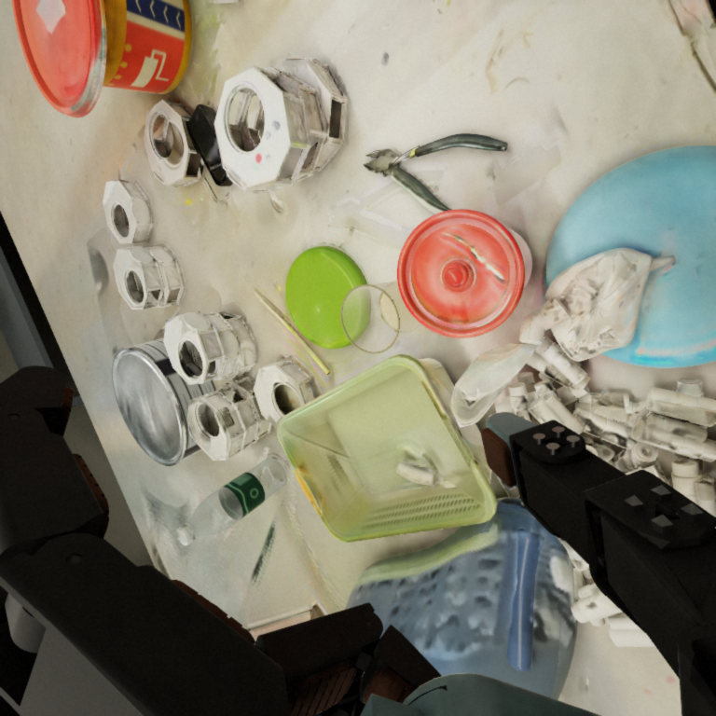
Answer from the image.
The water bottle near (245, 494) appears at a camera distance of 0.694 m.
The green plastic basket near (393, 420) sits 0.580 m from the camera.
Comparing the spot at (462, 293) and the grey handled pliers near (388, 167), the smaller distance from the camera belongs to the spot at (462, 293).
